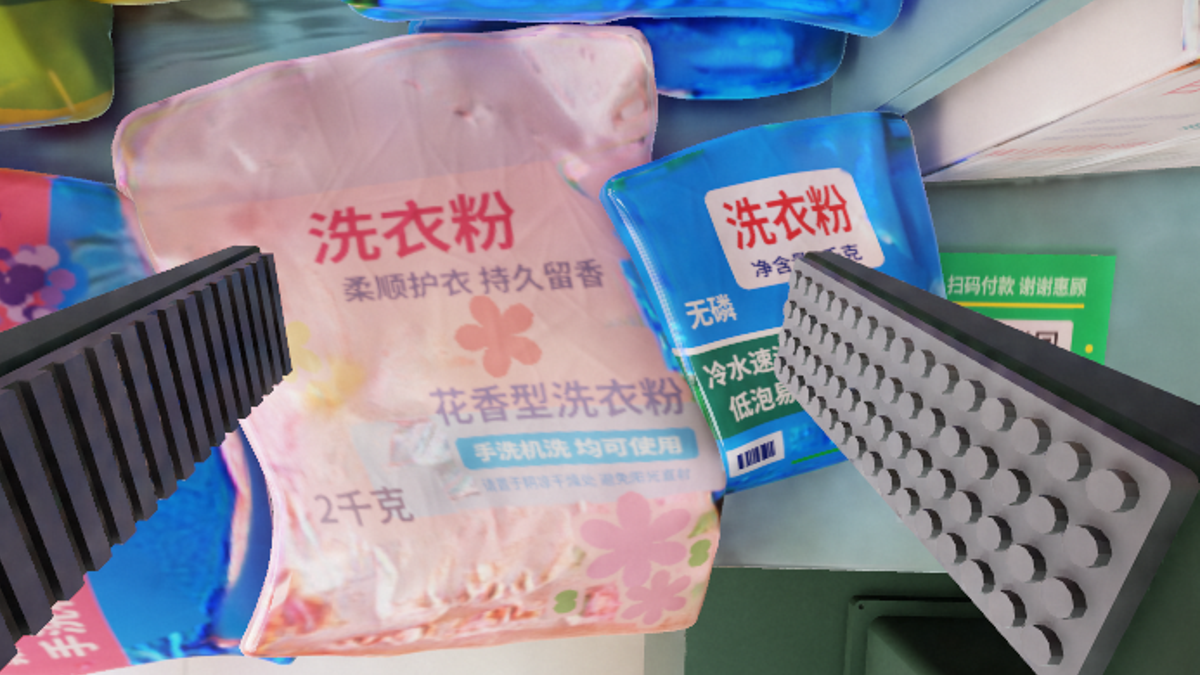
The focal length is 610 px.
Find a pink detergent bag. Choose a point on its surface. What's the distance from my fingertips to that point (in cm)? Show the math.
Where the fingertips would meet: pixel (532, 291), depth ≈ 12.1 cm
Pink detergent bag: pixel (475, 173), depth ≈ 30.3 cm
Forward = object depth - fingertip depth = 30.3 - 12.1 = 18.2 cm
Right of the fingertips ≈ -2.9 cm
Down from the fingertips ≈ -8.3 cm
Total distance = √(forward² + right² + down²) = √(18.2² + (-2.9)² + (-8.3)²) = 20.2 cm
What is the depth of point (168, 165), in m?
0.299
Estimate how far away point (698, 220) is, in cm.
30.0
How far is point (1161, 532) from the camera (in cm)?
4.2
